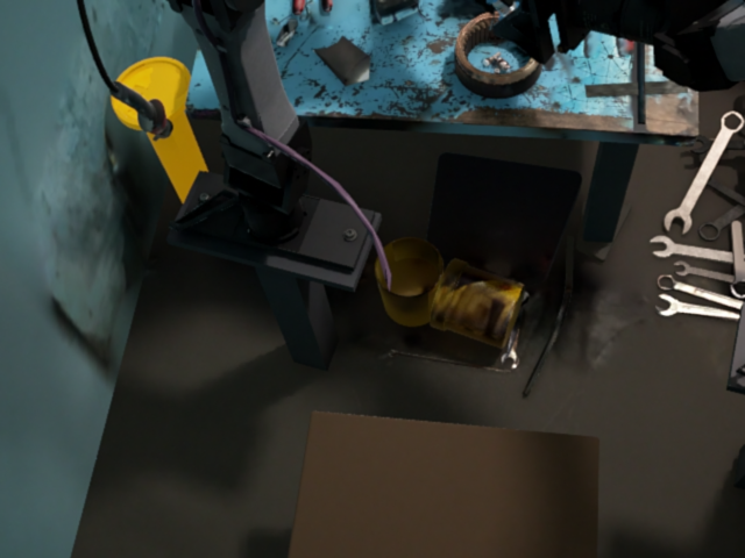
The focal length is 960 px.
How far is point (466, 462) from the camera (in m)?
1.070
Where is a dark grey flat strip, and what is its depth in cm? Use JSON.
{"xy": [604, 90], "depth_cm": 113.3}
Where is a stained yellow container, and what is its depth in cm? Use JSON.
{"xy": [495, 312], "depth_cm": 130.2}
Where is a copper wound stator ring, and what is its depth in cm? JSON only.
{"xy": [469, 72], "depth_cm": 111.9}
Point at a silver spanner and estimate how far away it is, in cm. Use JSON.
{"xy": [732, 302], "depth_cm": 137.4}
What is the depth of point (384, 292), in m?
1.331
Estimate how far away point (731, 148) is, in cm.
145.4
